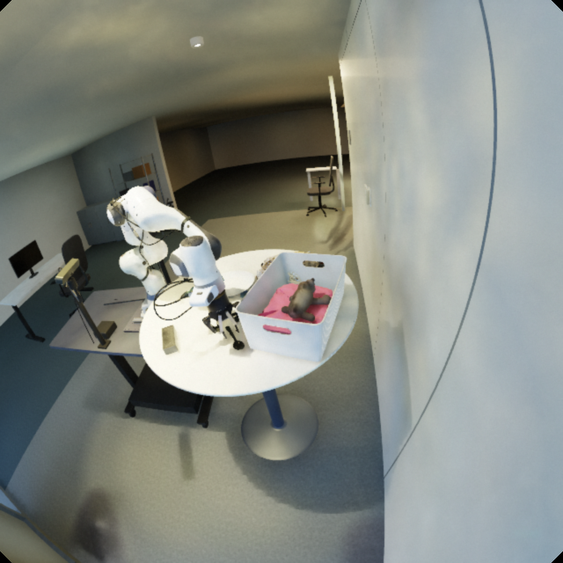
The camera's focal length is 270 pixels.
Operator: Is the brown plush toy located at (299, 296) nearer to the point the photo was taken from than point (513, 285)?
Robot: No.
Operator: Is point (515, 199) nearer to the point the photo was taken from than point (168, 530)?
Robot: Yes.
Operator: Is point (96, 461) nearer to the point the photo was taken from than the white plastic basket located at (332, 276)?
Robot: No.
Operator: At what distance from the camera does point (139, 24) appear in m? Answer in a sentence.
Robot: It's 0.903 meters away.
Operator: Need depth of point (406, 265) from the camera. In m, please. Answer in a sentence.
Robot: I'd say 1.042 meters.
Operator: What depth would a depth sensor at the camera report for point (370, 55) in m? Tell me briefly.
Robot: Roughly 1.020 meters from the viewpoint.
